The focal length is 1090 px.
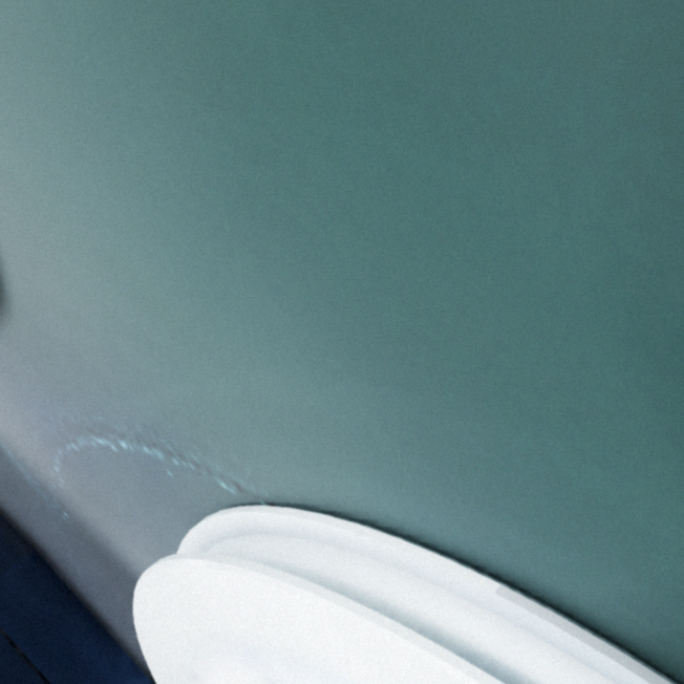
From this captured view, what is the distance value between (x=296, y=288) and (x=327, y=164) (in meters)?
0.02

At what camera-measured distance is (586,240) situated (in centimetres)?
7.1

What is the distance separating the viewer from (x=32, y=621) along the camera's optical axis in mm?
260

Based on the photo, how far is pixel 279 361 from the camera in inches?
4.49

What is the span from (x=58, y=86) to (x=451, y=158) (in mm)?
51

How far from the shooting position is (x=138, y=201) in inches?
4.47

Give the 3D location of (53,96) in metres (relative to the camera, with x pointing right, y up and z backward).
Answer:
(-0.029, 0.024, -0.112)

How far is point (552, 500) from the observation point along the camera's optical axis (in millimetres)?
94

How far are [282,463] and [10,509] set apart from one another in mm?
146

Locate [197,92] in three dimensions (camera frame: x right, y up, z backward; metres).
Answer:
(-0.012, 0.021, -0.094)

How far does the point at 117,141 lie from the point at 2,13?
1.6 cm

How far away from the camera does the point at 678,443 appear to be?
3.04 inches

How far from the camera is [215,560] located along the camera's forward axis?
133mm

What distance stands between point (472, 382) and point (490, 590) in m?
0.03

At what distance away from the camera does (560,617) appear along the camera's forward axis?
0.10 meters

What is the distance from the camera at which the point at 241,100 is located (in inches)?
3.53

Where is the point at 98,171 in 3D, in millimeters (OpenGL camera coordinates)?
(-25, 18, -116)
